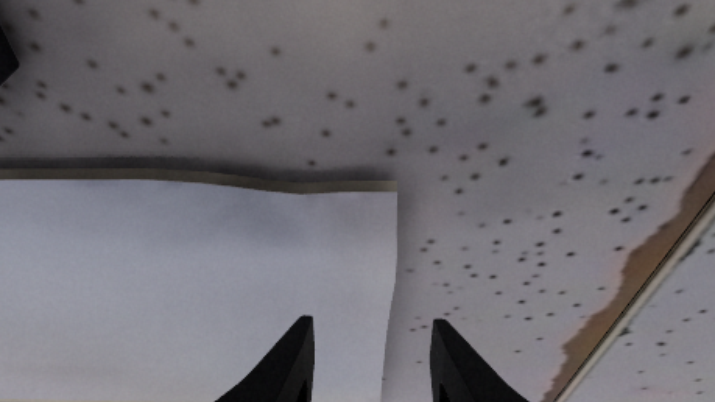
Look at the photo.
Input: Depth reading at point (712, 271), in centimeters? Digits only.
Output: 14.3
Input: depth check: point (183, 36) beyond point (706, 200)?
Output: no
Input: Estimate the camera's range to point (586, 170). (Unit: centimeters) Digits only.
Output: 11.3
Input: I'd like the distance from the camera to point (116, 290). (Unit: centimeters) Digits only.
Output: 15.0
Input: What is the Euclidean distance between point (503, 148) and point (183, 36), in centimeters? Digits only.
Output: 7.5
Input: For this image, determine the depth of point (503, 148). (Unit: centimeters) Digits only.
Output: 10.9
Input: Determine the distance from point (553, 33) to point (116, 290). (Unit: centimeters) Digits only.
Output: 14.8
